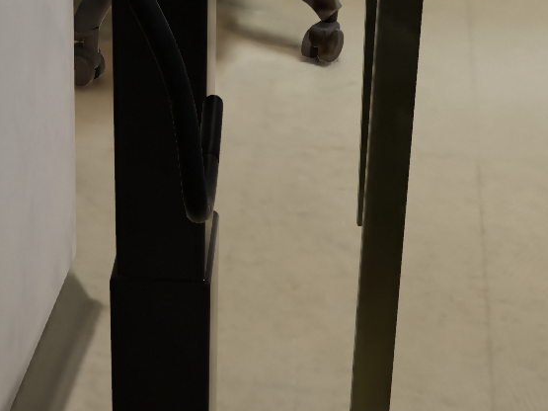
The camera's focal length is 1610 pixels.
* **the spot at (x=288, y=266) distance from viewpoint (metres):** 1.90
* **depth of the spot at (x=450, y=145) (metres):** 2.23
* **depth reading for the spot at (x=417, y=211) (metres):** 2.04
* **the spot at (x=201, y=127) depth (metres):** 0.45
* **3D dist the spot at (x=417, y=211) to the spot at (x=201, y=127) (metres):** 1.61
